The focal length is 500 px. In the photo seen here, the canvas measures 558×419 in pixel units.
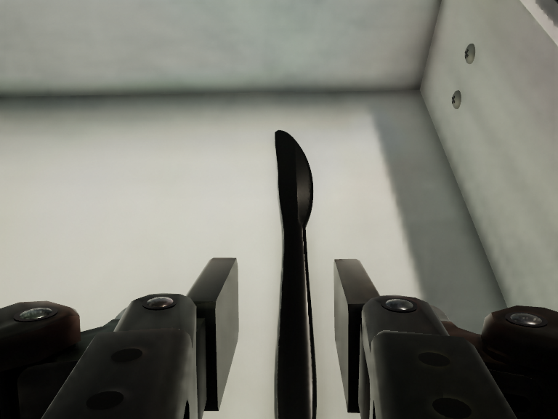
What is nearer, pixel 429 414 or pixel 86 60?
pixel 429 414

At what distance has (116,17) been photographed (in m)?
0.242

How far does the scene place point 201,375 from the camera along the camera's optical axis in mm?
86

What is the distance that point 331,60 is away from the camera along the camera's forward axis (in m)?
0.263

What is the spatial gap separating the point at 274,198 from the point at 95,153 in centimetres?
9.2

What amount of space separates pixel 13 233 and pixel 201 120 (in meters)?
0.104

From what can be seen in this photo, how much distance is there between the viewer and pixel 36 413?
0.237ft

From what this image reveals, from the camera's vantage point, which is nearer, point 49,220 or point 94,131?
point 49,220

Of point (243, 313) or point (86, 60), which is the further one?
point (86, 60)

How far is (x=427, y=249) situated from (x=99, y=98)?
0.190 metres

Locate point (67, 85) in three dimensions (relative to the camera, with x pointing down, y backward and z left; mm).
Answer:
(-67, -268, 114)

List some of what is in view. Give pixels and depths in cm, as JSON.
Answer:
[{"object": "black plastic knife", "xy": [296, 217], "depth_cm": 20.8}]

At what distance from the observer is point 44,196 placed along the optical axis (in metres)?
0.220

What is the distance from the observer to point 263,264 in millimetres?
195

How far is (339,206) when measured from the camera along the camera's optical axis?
8.51 inches

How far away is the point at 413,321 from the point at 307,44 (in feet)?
0.680

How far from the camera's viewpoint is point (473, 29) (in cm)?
20.6

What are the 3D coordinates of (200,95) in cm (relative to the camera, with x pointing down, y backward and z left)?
(-6.3, -27.4, 4.3)
